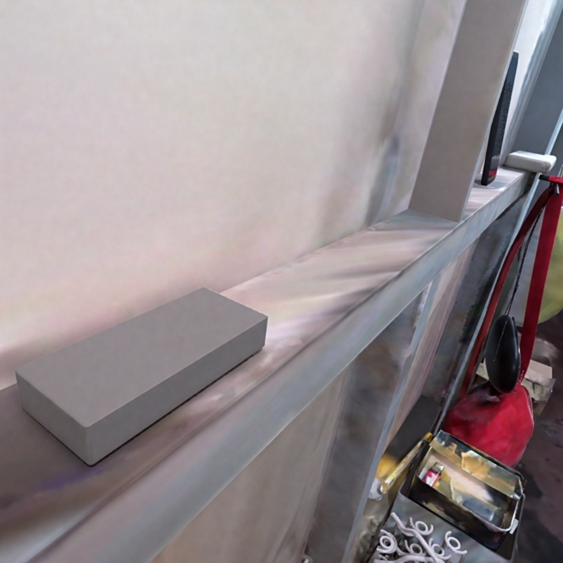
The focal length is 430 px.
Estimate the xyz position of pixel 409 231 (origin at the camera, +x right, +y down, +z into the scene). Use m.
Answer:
(0.108, -0.042, 0.366)

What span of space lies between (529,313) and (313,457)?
74.0cm

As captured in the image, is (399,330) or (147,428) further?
(399,330)

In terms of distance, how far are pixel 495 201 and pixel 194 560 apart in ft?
1.72

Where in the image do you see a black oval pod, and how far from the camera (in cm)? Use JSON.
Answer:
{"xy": [508, 349], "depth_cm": 92.1}

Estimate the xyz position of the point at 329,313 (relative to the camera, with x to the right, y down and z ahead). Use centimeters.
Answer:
(2.4, 1.6, 21.7)

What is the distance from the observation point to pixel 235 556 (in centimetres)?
38.8

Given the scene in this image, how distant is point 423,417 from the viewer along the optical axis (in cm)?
108.6

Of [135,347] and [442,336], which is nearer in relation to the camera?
[135,347]

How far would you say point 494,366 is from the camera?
951mm

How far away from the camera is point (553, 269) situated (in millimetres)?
1673

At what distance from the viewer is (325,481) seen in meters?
0.57

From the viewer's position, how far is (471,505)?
0.78 m

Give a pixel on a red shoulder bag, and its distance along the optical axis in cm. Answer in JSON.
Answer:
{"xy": [506, 422], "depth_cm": 98.0}

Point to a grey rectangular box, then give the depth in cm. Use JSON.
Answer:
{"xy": [209, 329], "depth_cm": 15.8}

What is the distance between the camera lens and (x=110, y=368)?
0.434ft

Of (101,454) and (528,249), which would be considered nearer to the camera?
(101,454)

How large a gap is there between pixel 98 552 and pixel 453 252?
1.298ft

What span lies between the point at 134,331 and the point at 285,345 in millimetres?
64

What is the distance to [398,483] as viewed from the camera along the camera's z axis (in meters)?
0.89
